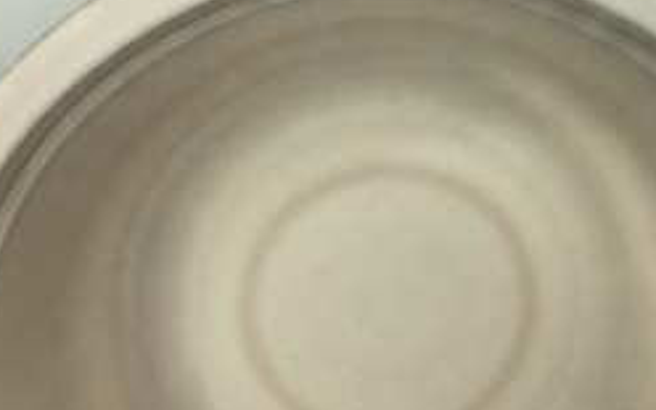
What's the camera's distance to the spot at (580, 194)? Answer in a sentence.

It's roughly 26.6 cm from the lens.

The spot at (514, 120) to the spot at (567, 302), how far? Tell me briefly.

Roughly 3.7 cm.

I'd like to know which is nearer the camera: the spot at (567, 302) or the spot at (91, 22). Answer in a sentence.

The nearer one is the spot at (91, 22).

Not the pixel distance, the real one: how far is the spot at (580, 194) from the spot at (583, 162)? Tell me briefly.

Best guess: 0.7 cm.

In this picture, how far from the camera is the spot at (406, 130)? Tell me briefly.

Approximately 26.5 cm.

